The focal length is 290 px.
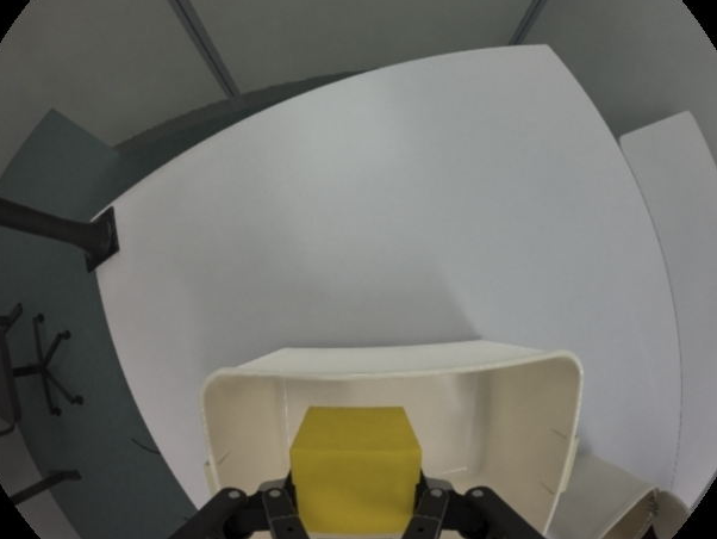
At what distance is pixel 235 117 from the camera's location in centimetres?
108.9

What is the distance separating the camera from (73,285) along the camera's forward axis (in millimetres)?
1015

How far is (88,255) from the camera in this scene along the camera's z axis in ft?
0.878

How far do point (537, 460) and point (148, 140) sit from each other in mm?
1676

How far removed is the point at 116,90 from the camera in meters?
0.677

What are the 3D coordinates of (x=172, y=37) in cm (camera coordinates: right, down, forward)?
(-61.1, -75.6, 58.4)

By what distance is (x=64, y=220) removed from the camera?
0.210m

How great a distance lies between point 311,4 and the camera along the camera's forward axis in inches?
24.76

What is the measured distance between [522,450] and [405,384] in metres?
0.131

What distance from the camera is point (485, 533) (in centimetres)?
8.5

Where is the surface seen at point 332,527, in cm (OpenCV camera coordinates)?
(-1.3, 13.6, 10.9)

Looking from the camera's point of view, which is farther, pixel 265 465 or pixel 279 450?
pixel 279 450

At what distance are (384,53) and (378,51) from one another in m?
0.027

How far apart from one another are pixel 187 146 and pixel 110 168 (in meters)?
0.549

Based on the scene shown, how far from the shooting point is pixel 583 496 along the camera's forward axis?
7.27 inches

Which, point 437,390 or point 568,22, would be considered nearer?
point 437,390

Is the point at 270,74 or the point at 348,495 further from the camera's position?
the point at 270,74
